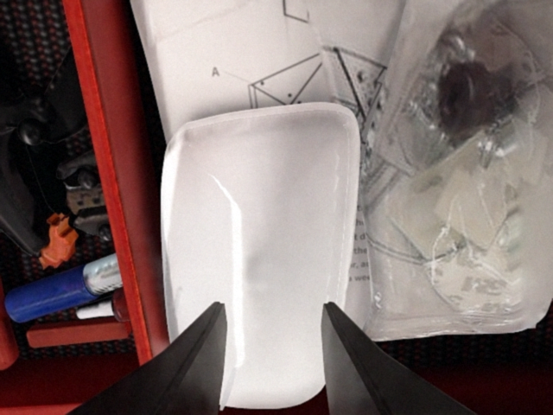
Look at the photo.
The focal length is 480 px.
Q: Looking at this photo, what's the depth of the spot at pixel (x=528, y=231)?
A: Approximately 153 millimeters.
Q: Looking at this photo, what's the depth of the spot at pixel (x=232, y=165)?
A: Approximately 138 millimeters.
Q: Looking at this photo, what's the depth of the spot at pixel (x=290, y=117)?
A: Approximately 136 millimeters.
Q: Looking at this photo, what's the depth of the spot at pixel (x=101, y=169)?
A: Approximately 124 millimeters.
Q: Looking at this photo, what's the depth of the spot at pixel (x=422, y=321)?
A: Approximately 165 millimeters.
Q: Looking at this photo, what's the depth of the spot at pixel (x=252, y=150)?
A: Approximately 137 millimeters.
